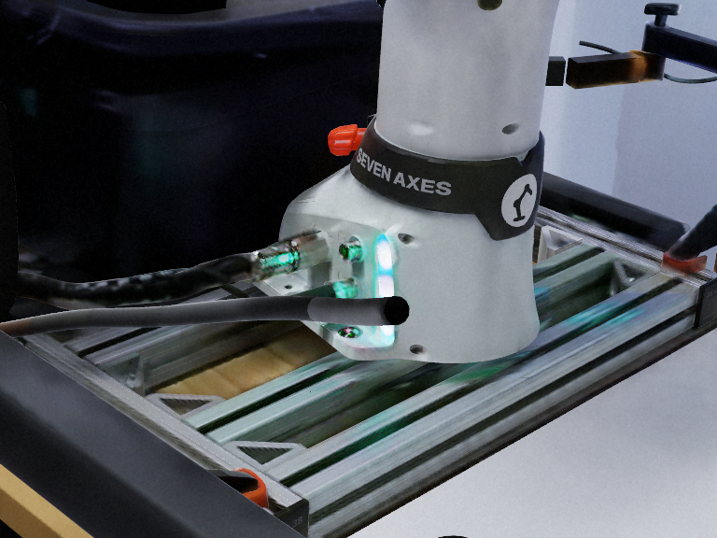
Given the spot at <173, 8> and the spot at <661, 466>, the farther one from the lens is the spot at <173, 8>.
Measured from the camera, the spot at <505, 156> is 0.853 meters away.
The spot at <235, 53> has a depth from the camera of 0.964 meters.
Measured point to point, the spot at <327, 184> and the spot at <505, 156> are 0.146 meters apart.
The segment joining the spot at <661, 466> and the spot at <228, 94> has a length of 0.415 meters.
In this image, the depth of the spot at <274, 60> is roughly 1.000 meters.
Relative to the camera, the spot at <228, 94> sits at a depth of 1.007 meters.
